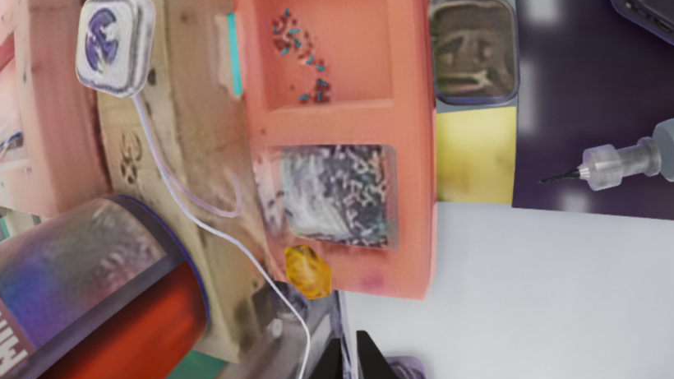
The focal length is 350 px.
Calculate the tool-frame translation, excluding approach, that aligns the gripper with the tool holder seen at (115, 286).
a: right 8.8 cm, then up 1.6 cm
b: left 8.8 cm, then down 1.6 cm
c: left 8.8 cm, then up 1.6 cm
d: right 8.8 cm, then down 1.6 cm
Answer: c
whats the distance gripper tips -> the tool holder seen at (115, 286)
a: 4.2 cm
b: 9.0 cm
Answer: b
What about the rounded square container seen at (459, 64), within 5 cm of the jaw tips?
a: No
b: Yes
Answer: a
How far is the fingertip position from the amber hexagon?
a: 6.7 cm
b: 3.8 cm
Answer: a
